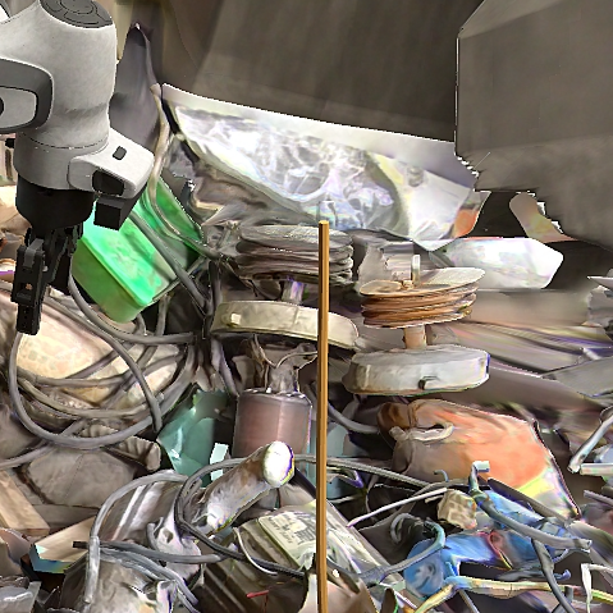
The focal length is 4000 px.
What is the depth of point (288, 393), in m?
4.075
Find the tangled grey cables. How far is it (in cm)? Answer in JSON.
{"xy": [190, 367], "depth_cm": 415.1}
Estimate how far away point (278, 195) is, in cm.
426.0
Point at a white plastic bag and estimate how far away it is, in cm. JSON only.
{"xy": [440, 209], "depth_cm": 420.6}
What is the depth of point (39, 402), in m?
4.142
